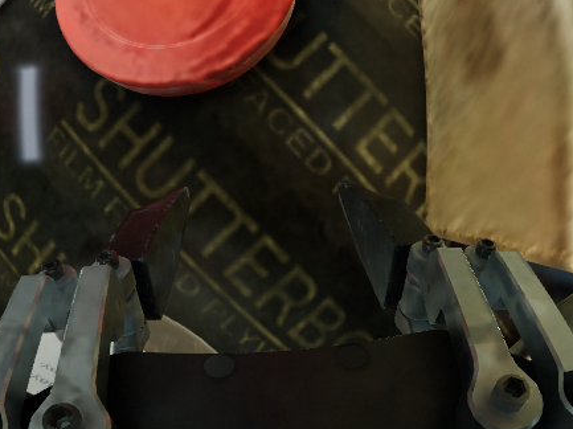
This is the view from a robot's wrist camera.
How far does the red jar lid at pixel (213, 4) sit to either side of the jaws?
0.9 inches to the left
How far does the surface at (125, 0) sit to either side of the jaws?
2.6 inches to the left
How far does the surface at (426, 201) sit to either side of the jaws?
3.5 inches to the right
